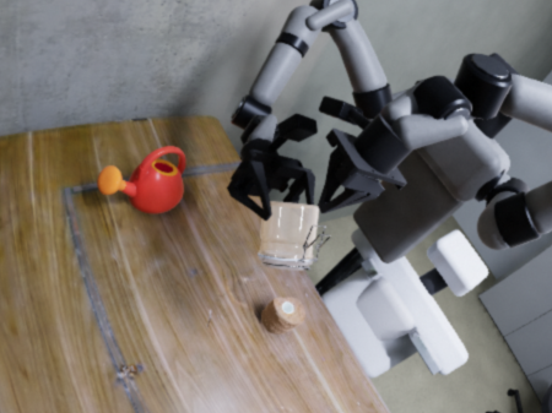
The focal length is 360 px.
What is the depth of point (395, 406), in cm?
173.0
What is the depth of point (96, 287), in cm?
59.4
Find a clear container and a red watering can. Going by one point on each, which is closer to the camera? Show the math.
Clear container: at (297, 237), depth ≈ 47.0 cm
Red watering can: at (156, 194), depth ≈ 70.5 cm
Comparison: 47.0 < 70.5
Closer: clear container
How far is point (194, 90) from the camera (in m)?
0.92
